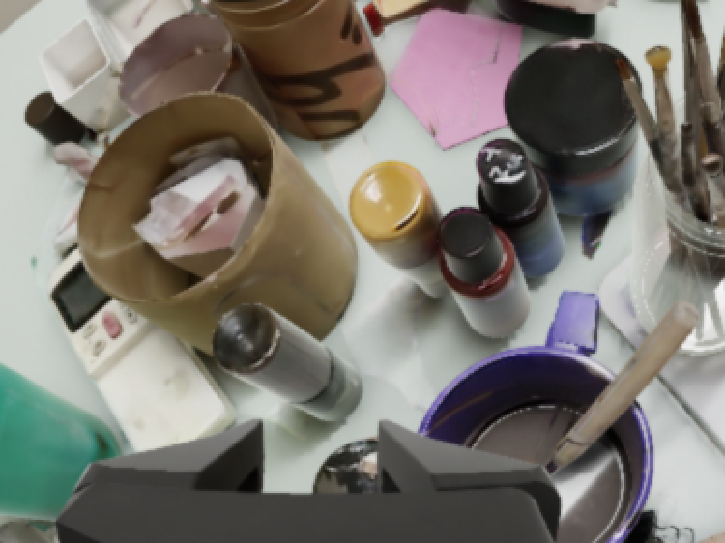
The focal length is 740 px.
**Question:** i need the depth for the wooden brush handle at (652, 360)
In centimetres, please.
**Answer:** ~22.1 centimetres

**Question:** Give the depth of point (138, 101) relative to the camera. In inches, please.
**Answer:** ~16.3 inches

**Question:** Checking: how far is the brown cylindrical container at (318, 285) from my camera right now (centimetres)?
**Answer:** ~36.3 centimetres

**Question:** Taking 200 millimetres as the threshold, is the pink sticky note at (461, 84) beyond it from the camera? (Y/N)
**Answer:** Y

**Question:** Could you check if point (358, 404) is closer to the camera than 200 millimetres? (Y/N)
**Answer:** N

